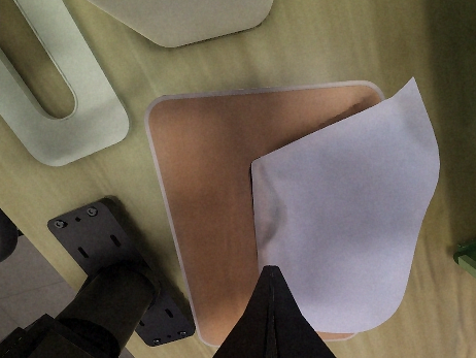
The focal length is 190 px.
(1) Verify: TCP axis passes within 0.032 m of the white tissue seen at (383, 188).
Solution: No.
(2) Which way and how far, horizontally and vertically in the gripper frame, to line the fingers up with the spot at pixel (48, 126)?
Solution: Left 0.200 m, then up 0.063 m.
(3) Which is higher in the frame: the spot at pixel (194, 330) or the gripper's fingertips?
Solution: The gripper's fingertips.
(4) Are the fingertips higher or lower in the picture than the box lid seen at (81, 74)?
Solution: Lower.
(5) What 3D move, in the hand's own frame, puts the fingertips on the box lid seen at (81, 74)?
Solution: Left 0.158 m, then up 0.105 m, then forward 0.110 m.
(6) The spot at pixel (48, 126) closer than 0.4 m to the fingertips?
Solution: Yes.
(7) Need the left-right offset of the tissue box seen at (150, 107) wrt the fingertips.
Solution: Left 0.058 m.
